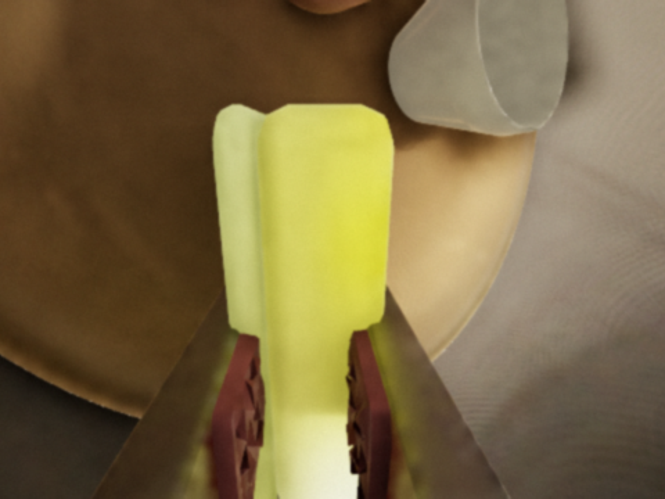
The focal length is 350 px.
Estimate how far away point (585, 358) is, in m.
0.189
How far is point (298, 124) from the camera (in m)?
0.041
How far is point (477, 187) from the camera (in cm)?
18.2
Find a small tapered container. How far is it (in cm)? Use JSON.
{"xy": [445, 72], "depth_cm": 12.4}
